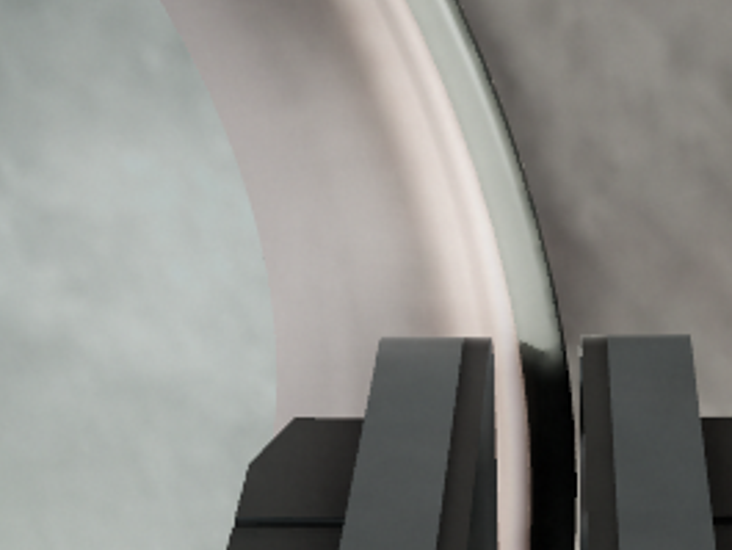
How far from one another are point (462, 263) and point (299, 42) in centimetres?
1.8

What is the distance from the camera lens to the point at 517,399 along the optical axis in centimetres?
14.4

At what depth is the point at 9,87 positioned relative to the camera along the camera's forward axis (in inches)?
6.52

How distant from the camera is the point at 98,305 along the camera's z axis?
0.171m

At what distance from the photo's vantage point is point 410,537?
12.2 cm

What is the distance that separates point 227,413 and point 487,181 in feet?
0.130

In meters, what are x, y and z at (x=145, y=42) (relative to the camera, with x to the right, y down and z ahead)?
(-0.015, -0.015, 0.157)

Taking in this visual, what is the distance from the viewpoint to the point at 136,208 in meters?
0.165

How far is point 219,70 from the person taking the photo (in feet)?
0.508

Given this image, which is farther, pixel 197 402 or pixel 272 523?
pixel 197 402

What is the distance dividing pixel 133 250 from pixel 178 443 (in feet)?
0.051

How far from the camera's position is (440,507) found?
12.5cm

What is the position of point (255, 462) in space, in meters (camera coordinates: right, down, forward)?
(-0.006, 0.011, 0.136)

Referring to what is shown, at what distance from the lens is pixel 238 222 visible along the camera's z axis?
160 mm

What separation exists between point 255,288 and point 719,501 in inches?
1.71

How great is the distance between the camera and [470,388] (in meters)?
0.135

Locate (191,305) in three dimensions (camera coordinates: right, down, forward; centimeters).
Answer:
(-1.2, 0.2, 16.6)
